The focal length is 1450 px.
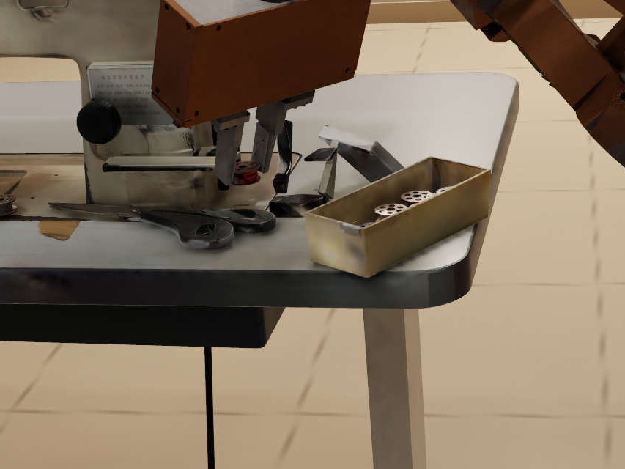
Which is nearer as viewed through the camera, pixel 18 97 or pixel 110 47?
pixel 110 47

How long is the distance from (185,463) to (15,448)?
30.7cm

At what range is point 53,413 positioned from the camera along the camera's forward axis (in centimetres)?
254.7

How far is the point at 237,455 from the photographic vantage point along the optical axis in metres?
2.362

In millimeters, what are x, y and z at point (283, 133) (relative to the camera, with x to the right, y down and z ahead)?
(-24, -85, 1212)

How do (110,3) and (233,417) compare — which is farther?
(233,417)

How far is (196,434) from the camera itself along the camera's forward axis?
8.002ft

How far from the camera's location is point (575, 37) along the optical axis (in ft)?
2.510

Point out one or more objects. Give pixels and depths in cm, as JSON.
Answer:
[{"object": "tan scrap", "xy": [54, 230], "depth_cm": 121.2}, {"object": "red thread bobbin", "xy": [244, 172], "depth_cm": 110.2}, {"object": "metal bobbin", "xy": [4, 201], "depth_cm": 125.3}, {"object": "beige bobbin tray", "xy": [413, 237], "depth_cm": 109.6}, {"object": "black handled scissors", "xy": [170, 218], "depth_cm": 119.0}]

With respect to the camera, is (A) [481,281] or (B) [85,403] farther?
(A) [481,281]

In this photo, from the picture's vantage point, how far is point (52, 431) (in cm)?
248.5

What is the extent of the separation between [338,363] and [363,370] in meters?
0.057

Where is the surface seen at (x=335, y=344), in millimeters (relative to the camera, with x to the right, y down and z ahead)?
(42, 205, 2720)

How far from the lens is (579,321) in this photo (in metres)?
2.731

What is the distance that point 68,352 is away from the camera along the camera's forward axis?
9.099 ft

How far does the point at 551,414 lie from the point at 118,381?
785 millimetres

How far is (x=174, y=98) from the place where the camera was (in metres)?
1.011

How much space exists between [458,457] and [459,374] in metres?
0.288
